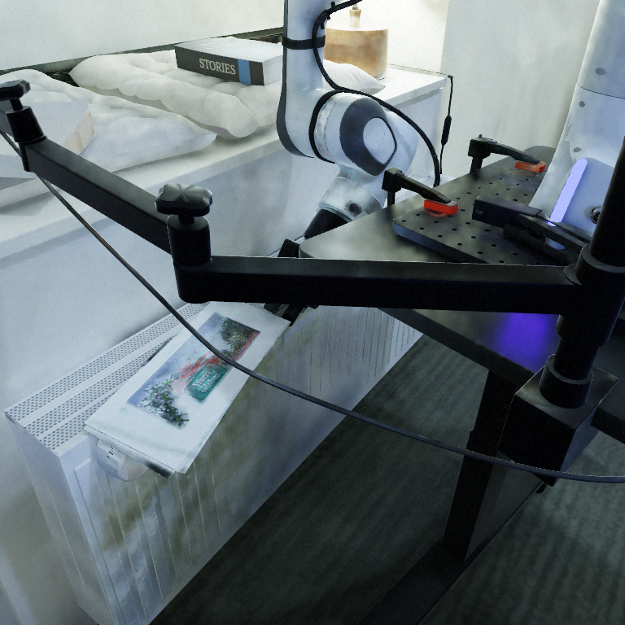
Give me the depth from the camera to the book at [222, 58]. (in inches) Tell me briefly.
About 38.4 in.
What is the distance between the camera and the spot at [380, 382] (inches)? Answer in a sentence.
I'd estimate 61.3 in.
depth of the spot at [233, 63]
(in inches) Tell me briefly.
Depth: 38.0 in.
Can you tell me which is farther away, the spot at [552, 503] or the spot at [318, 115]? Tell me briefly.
Looks like the spot at [552, 503].
